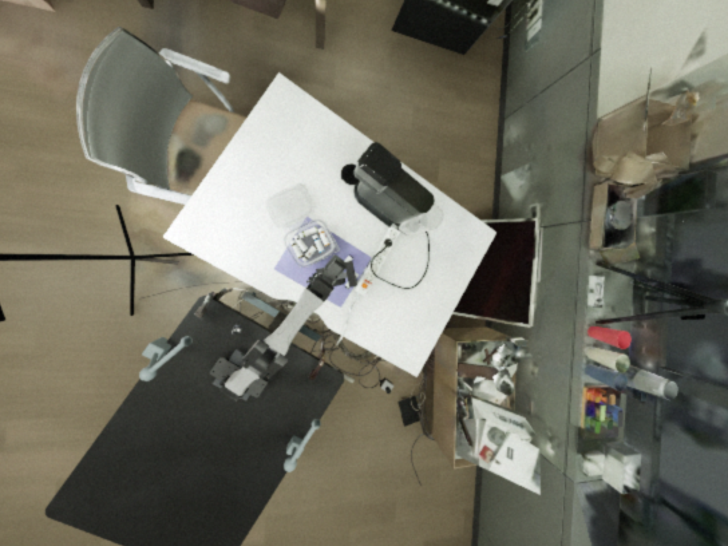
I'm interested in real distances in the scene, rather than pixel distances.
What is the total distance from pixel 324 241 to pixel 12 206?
6.119ft

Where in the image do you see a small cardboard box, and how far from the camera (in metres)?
(621, 232), 1.270 metres

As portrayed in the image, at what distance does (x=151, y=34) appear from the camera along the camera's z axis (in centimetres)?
160.5

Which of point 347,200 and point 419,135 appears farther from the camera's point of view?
point 419,135

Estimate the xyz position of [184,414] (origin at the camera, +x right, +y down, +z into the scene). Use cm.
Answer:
(-68.0, 53.1, 105.7)

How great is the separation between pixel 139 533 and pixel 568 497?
6.365 ft

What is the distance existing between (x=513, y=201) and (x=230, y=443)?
2.138 metres

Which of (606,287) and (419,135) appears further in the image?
(419,135)

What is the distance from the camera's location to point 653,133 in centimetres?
127.3

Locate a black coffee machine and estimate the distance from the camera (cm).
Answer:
[394,202], 96.7 cm

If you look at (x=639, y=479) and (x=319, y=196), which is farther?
(x=639, y=479)

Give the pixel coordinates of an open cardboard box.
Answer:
(685, 134)

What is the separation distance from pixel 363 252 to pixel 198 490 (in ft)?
3.681

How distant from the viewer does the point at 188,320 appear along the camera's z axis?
41.04 inches

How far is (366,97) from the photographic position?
1.858 metres

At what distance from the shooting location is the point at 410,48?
189.6cm

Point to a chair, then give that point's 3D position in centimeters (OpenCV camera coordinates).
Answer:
[138, 83], at (-84.0, -71.0, 99.2)

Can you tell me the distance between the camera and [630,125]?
3.774 feet

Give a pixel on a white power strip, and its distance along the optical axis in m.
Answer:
(361, 288), 1.139 m

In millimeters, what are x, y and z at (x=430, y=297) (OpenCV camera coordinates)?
(313, 112, 1239)

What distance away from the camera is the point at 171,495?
3.489ft

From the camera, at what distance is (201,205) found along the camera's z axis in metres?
1.044

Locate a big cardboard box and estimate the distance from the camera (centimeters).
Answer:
(470, 408), 162.8 centimeters
